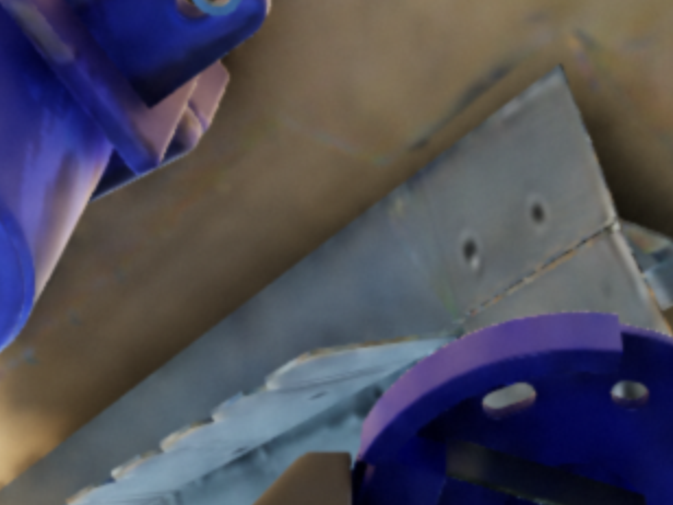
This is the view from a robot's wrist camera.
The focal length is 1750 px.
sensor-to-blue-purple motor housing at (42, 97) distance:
17.2 centimeters.
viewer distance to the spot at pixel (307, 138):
20.3 centimeters.
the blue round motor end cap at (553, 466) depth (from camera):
9.9 centimeters.
